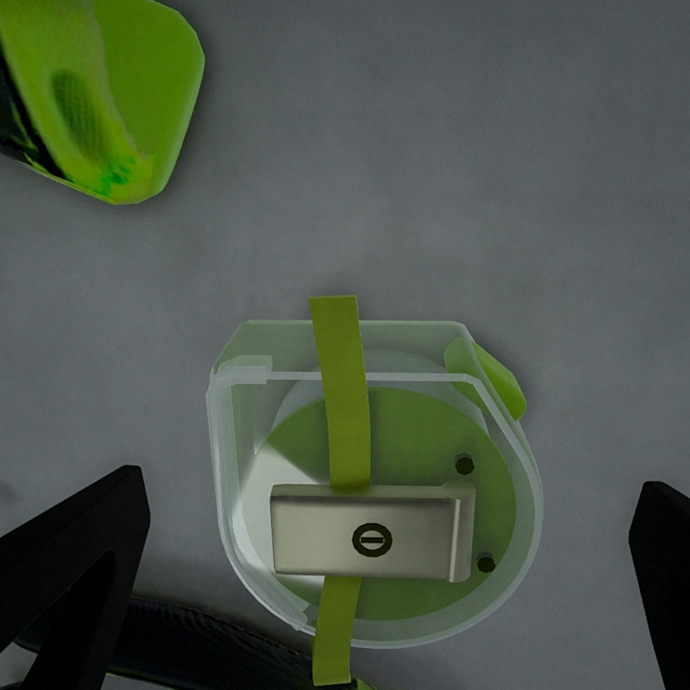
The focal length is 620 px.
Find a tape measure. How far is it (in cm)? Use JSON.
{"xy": [399, 513], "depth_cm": 10.7}
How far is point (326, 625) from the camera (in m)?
0.117
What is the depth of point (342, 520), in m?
0.108
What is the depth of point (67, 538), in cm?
8.6
